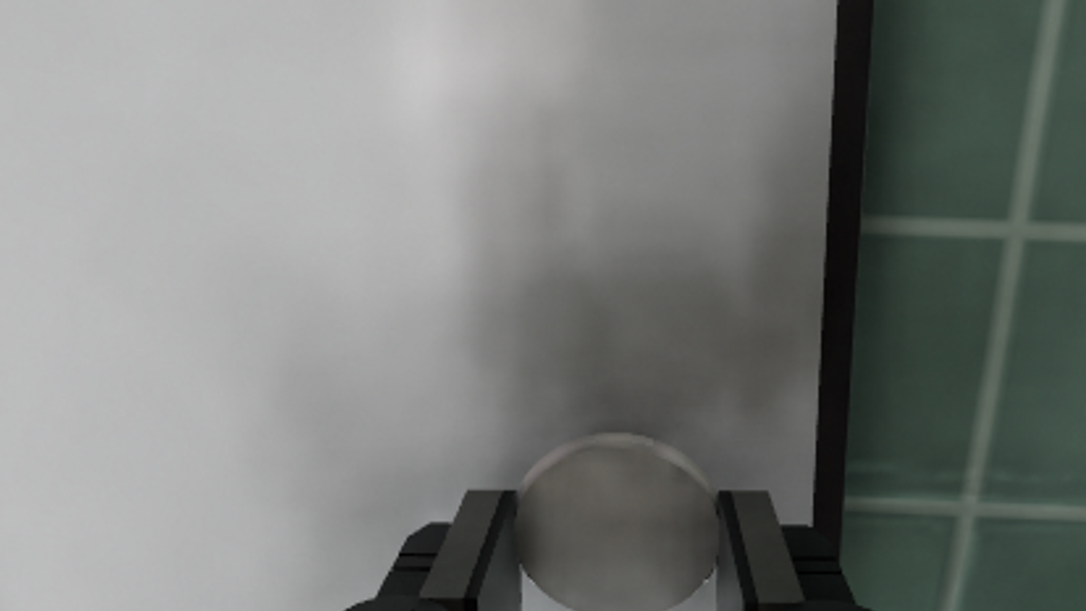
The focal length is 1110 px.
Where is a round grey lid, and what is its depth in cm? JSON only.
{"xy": [586, 494], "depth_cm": 15.0}
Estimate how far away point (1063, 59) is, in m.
0.151
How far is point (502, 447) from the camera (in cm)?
17.4
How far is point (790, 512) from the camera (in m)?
0.176
